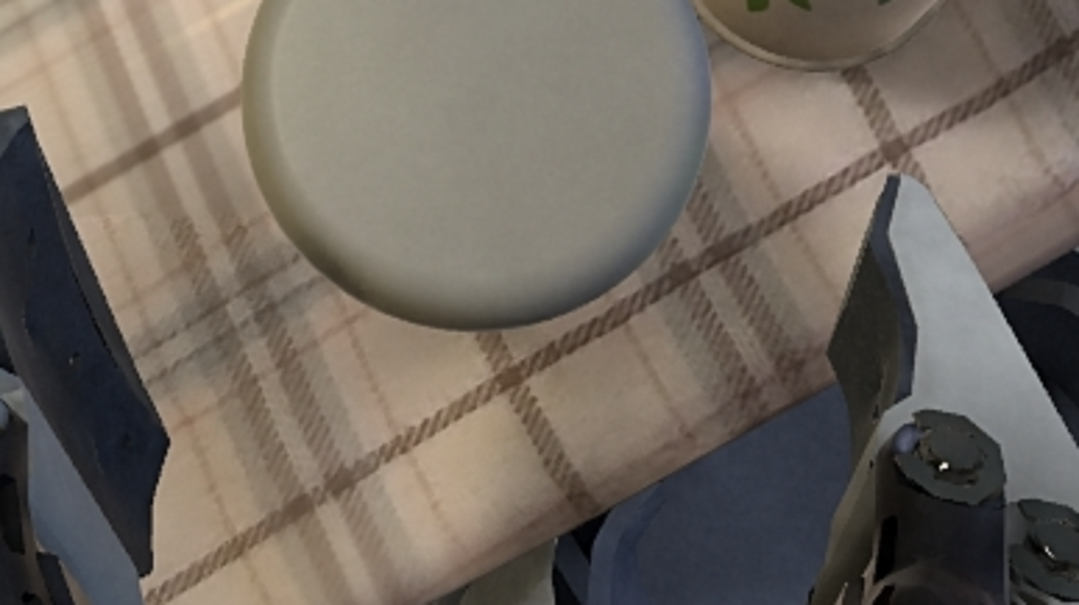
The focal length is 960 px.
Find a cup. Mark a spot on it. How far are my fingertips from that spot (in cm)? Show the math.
Where the fingertips would meet: pixel (483, 158), depth: about 13.1 cm
Cup: pixel (447, 37), depth: about 13.4 cm
Ahead = object depth - fingertip depth = 13.4 - 13.1 = 0.3 cm
Right of the fingertips: about -0.5 cm
Down from the fingertips: about -1.7 cm
Straight-line distance = sqrt(ahead^2 + right^2 + down^2) = sqrt(0.3^2 + (-0.5)^2 + (-1.7)^2) = 1.8 cm
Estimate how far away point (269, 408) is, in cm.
23.1
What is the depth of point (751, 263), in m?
0.232
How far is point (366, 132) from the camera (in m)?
0.133
